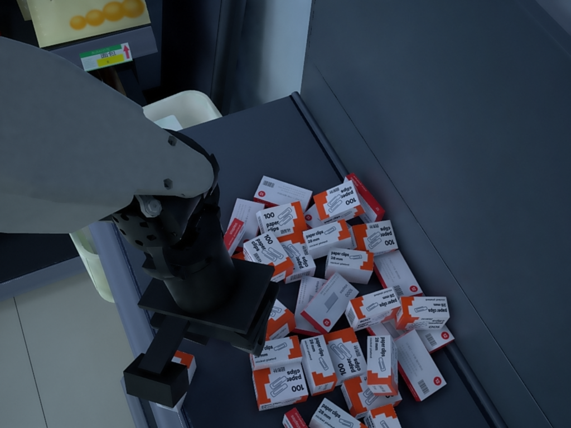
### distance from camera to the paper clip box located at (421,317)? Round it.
0.66 m

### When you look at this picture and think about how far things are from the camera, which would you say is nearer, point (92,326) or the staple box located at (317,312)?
The staple box located at (317,312)

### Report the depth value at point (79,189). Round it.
0.34 m

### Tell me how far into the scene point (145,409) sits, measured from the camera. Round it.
1.42 m

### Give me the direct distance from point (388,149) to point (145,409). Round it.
1.00 m

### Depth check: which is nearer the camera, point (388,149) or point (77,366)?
Point (388,149)

